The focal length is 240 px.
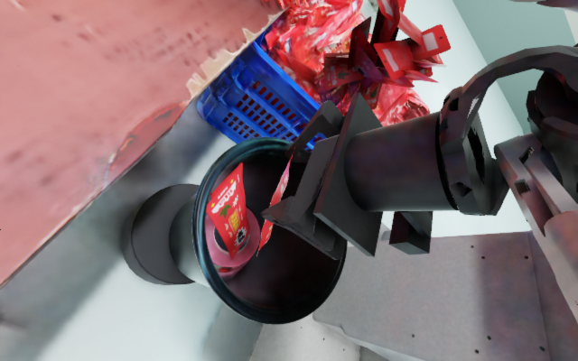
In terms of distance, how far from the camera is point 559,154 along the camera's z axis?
0.089 meters

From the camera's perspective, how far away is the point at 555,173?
9.5 centimetres

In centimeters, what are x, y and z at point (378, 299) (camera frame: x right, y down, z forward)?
(15.4, 20.4, 41.5)

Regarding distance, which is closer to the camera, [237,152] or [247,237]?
[237,152]

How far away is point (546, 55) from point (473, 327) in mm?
340

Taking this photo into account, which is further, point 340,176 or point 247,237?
point 247,237

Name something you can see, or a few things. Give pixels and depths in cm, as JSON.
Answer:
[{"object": "low stand", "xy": [138, 245], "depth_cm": 45.2}, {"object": "red packet", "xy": [282, 188], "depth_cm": 24.0}, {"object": "blue crate", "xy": [234, 87], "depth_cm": 61.9}]

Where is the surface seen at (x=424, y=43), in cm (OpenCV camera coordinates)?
(25.9, -26.1, 46.0)

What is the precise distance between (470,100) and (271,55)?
540 mm

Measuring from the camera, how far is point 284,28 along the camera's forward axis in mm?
573

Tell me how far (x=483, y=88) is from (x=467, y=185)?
4.2 cm

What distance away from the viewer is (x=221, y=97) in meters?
0.636

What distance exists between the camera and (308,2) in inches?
22.16

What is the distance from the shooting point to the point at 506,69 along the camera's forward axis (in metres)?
0.097

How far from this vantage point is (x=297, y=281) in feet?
1.312

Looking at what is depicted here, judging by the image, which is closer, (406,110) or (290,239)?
(290,239)

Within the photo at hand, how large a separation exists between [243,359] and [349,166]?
1.382 ft

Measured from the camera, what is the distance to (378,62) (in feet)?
1.595
